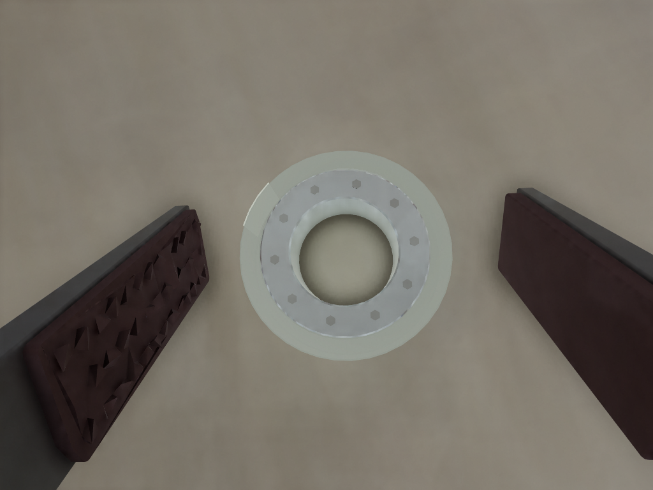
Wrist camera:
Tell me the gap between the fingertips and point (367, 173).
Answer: 1.6 cm
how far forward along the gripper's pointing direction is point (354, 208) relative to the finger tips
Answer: 0.9 cm
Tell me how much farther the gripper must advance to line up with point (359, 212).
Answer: 1.1 cm
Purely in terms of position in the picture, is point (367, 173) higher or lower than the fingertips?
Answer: higher
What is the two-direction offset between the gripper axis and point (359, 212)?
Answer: 0.2 cm to the right and 0.3 cm up
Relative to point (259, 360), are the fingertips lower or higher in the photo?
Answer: higher
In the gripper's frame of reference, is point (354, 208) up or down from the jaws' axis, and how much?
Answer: 0.5 cm up
